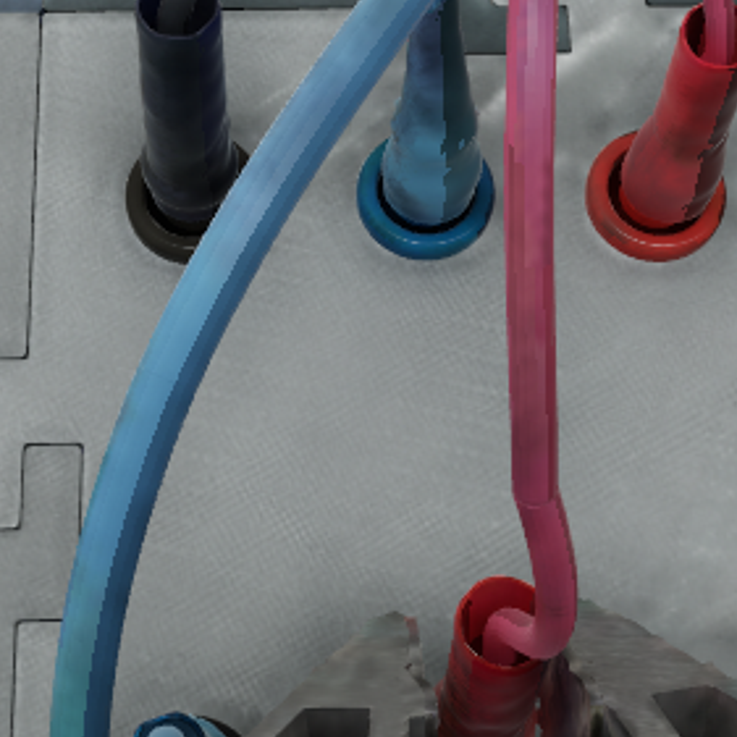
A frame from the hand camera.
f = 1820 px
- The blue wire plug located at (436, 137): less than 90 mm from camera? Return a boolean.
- False
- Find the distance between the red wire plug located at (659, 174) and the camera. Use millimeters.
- 168 mm, roughly.
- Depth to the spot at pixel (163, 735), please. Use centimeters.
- 13 cm.
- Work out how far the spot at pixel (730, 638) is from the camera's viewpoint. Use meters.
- I'd say 0.17 m.
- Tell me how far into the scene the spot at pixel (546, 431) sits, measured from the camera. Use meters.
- 0.09 m.
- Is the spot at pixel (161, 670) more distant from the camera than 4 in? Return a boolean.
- True
